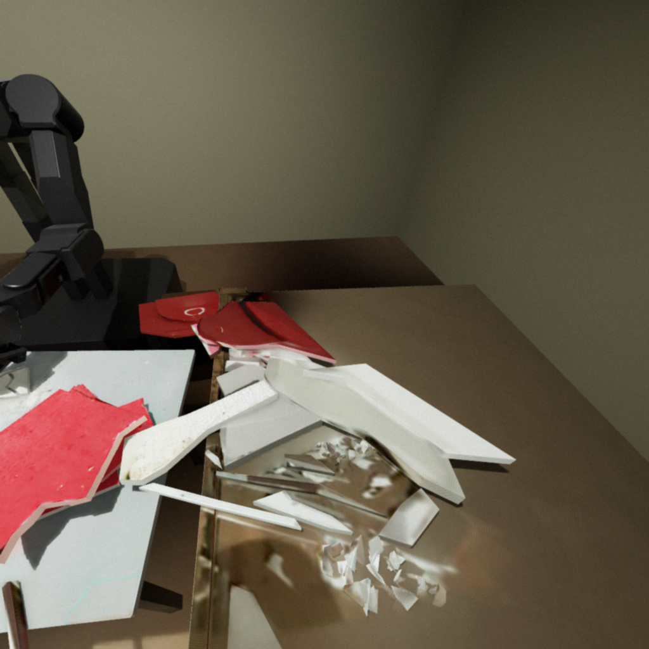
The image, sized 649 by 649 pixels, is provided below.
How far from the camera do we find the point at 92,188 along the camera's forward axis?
174.0cm

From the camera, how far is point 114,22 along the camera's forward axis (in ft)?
4.392

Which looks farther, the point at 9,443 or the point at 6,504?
the point at 9,443

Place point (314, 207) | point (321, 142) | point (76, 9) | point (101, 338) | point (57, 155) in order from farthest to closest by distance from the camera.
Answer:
point (314, 207)
point (321, 142)
point (76, 9)
point (101, 338)
point (57, 155)

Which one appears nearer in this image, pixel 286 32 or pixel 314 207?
pixel 286 32

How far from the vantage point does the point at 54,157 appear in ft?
2.479

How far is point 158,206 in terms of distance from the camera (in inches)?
75.04

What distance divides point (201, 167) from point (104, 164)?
0.525 meters

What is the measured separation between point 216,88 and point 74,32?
0.614 m

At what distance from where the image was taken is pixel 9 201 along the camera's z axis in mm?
1671

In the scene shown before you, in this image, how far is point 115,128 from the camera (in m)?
1.586

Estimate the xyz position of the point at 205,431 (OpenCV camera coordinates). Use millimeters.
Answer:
(-223, 202, 543)

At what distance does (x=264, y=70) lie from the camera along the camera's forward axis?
5.245 ft

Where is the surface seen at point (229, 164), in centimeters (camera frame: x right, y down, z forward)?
(-61.3, -102.9, 185.9)

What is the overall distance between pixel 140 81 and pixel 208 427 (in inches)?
73.95

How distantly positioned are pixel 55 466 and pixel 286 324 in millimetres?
503

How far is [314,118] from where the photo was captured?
5.980 feet

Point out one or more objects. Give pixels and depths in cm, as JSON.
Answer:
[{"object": "red panel", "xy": [154, 319], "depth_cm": 102.7}]
